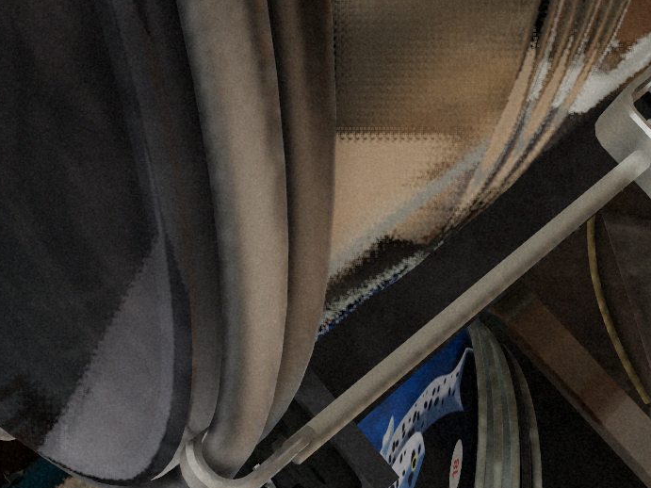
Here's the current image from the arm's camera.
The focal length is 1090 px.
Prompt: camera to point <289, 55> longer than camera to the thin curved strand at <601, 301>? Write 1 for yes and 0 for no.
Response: 0

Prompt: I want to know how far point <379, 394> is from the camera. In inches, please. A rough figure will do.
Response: About 7 in.

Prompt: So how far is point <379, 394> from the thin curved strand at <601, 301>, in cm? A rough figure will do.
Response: About 69 cm.

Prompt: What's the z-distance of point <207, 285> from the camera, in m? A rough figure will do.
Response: About 0.13 m.

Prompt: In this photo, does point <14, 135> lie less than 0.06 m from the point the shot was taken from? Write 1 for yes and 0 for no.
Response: 0

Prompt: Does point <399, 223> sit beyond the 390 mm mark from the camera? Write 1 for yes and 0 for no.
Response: 0

